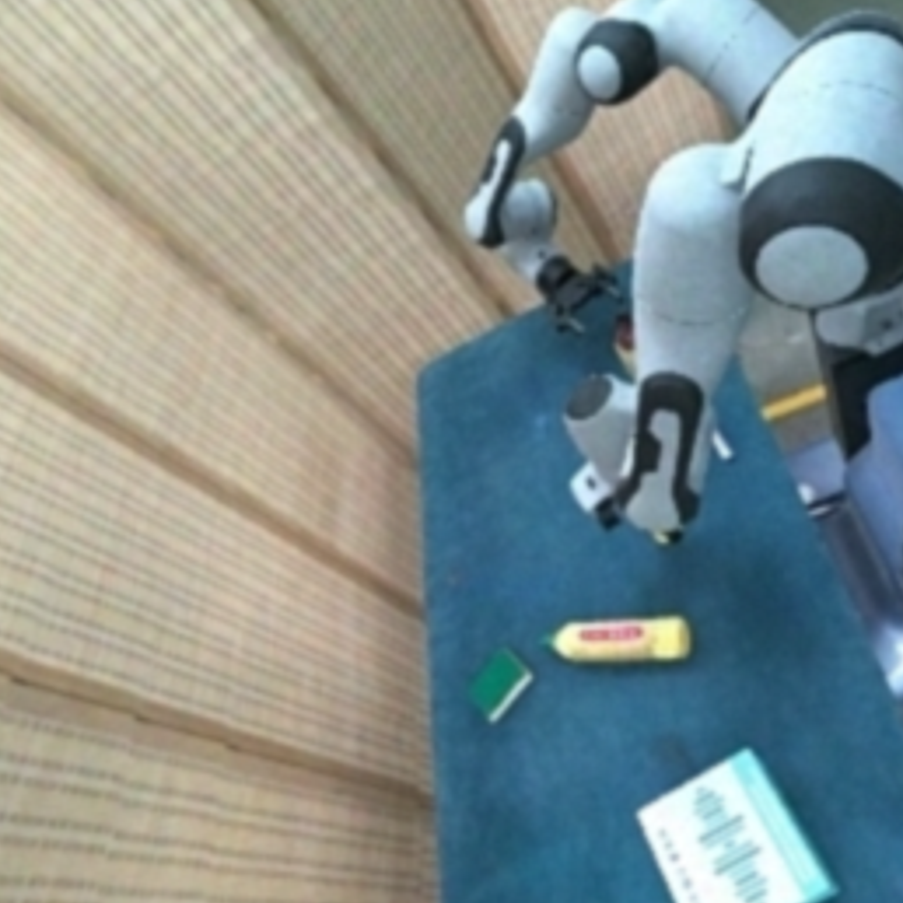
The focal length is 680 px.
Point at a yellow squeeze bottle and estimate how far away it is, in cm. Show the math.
Location: (603, 635)
Edges: (553, 640), (689, 640)
Apparent size = 689 - 553 = 136 px
Physical size: about 21.5 cm
Depth = focal length * physical size / apparent size = 680 * 21.5 / 136 = 107.5 cm
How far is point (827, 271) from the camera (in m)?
0.417
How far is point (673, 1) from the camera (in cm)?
87.0
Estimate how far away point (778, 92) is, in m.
0.464
